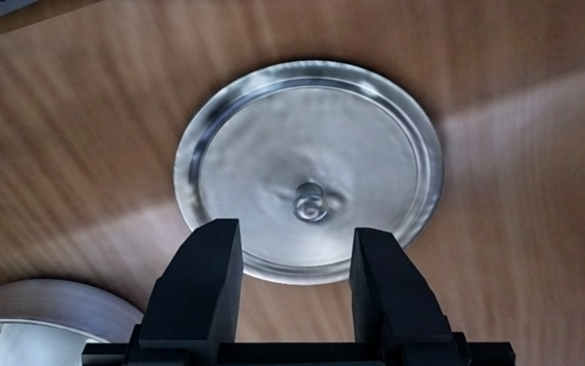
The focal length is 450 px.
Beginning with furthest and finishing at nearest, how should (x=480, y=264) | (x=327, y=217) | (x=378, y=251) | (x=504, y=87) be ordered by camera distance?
(x=480, y=264), (x=327, y=217), (x=504, y=87), (x=378, y=251)

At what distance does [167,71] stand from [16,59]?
1.84 inches

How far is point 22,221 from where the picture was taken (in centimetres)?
17.7

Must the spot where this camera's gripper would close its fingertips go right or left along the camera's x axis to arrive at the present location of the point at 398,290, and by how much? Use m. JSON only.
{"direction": "right", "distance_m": 0.024}

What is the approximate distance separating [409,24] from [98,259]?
152mm

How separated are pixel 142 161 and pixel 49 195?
41mm

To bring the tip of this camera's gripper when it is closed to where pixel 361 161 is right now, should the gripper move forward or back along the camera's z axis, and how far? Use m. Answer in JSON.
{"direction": "forward", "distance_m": 0.019}

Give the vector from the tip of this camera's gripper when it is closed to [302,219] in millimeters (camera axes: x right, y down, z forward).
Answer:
(3, -8, 20)

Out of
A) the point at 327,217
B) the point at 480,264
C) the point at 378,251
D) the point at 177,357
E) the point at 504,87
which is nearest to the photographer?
the point at 177,357

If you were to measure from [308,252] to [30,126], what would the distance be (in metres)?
0.11

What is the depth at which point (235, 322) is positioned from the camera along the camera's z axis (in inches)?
4.97

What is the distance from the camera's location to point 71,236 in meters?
0.18

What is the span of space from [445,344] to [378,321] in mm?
15

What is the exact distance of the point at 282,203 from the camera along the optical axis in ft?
0.55

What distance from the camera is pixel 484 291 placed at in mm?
205

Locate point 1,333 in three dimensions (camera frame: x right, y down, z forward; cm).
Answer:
(-12.1, 6.3, 18.6)

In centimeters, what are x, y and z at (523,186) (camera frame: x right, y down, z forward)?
(8.9, 0.1, 17.2)

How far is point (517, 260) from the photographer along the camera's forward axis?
19.4cm

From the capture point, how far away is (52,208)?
173mm

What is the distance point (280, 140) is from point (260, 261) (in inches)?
2.31

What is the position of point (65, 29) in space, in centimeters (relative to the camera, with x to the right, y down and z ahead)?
(-6.8, -4.6, 13.5)

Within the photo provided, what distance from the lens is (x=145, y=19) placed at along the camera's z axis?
13.4 cm

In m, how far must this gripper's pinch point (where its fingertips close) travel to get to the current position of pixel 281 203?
0.03

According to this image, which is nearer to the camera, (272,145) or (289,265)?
(272,145)

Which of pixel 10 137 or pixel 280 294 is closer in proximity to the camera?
pixel 10 137

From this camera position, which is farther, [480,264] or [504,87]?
[480,264]

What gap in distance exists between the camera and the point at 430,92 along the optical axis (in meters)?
0.15
